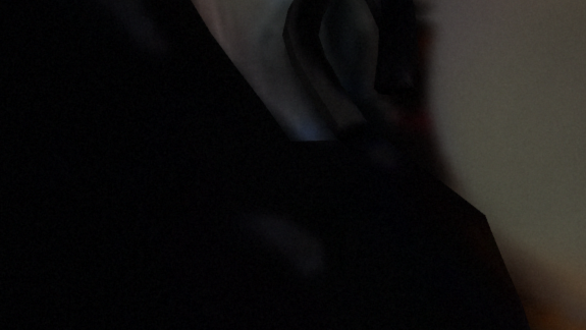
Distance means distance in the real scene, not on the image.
- the spot at x=490, y=280 distance from the spot at x=394, y=268: 13 millimetres
- the spot at x=193, y=91 distance from viewpoint: 461 millimetres
- camera range to the black string at x=392, y=9: 472 millimetres
- viewer distance to the spot at x=132, y=230: 440 millimetres
- the spot at x=92, y=26 camera distance: 468 millimetres
- distance from the spot at x=132, y=230 to the spot at x=92, y=26: 40 millimetres
- the spot at x=167, y=87 range from camera: 461 millimetres
- distance from camera to the spot at x=517, y=72: 470 millimetres
